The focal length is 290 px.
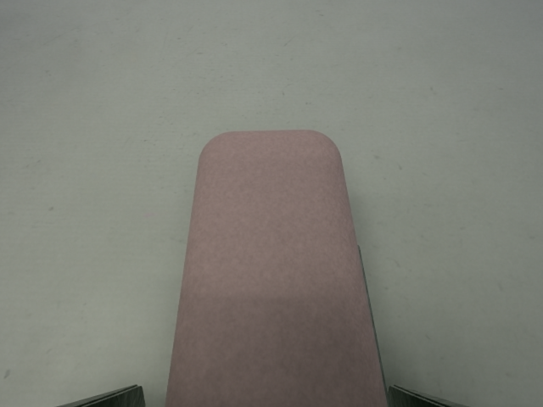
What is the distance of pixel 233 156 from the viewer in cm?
12.3

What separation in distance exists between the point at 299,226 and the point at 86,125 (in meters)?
0.193

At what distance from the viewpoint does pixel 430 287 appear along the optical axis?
5.91 inches

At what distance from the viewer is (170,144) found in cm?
20.2

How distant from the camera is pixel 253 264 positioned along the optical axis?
97 millimetres

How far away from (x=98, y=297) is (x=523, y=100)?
1.044ft

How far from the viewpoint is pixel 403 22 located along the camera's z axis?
0.280 m

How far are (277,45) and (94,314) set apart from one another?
24.9cm

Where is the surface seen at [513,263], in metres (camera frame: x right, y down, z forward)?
(0.131, 0.032, 0.157)

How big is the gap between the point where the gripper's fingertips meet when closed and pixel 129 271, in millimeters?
92

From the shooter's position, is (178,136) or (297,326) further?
(178,136)

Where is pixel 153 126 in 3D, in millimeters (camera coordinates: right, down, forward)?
(-86, -56, 211)

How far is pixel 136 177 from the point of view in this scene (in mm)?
188

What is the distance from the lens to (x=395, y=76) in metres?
0.238

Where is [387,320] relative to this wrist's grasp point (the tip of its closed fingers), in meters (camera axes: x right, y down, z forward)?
(0.060, -0.009, 0.033)

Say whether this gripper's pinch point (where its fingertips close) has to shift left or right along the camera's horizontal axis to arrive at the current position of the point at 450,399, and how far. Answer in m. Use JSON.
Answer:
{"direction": "right", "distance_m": 0.081}

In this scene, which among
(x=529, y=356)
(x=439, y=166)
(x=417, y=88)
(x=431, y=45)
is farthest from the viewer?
(x=431, y=45)

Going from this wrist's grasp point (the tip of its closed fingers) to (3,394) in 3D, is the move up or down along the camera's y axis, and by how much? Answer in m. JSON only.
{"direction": "down", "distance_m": 0.018}

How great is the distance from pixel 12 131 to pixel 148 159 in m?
0.108

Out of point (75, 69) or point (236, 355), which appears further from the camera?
point (75, 69)

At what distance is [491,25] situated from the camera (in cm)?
27.7

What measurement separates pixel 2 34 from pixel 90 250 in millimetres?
267

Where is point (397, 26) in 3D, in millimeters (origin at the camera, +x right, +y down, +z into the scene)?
(120, -169, 277)

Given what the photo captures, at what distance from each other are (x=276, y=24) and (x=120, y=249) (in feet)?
0.816

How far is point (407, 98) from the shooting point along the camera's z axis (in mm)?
225

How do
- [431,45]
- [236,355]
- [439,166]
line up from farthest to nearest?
[431,45] > [439,166] > [236,355]

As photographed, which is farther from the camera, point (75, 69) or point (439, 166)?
point (75, 69)
